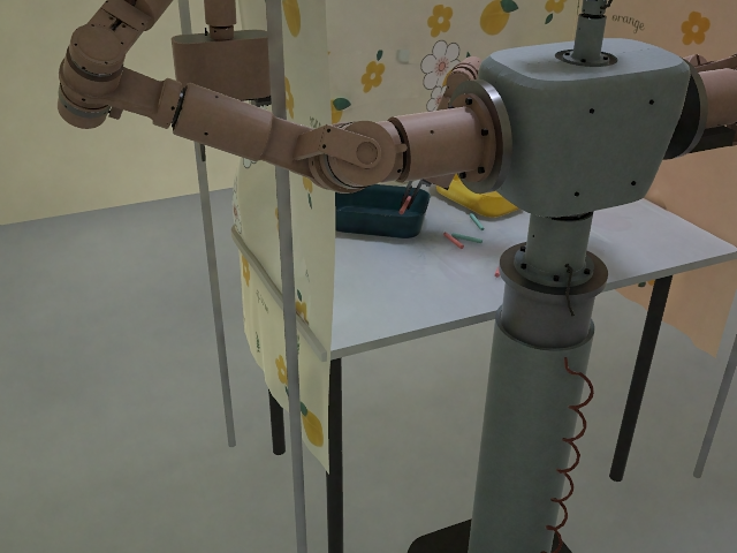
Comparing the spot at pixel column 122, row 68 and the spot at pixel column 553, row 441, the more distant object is the spot at pixel column 553, row 441.
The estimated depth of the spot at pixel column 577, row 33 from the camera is 115 cm.
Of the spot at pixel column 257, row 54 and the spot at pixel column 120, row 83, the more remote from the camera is the spot at pixel column 257, row 54.
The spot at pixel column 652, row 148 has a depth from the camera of 119 cm.
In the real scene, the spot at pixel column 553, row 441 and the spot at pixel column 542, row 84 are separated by 70 cm, point to point.
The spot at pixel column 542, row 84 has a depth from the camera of 107 cm.
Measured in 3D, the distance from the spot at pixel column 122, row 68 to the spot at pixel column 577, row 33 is 64 cm.
